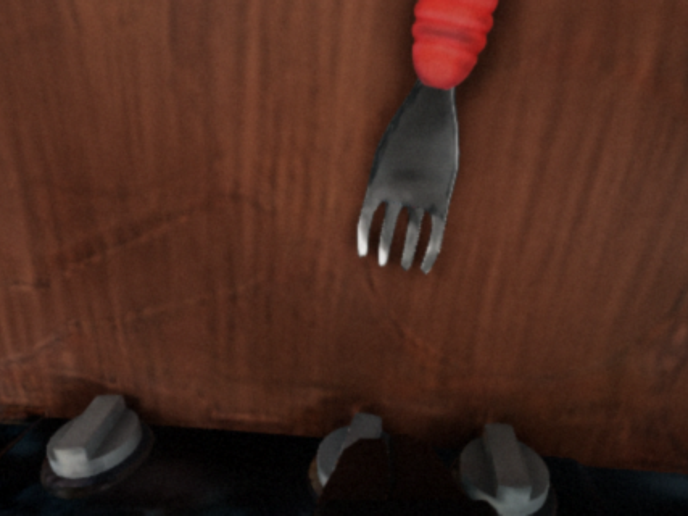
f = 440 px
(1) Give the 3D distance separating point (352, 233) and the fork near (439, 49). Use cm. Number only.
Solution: 5.9
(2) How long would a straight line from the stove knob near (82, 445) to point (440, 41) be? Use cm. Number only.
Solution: 16.2
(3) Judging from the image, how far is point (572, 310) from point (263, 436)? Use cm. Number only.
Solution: 12.1
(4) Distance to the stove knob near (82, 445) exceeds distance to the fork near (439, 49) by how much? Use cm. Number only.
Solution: 4.2
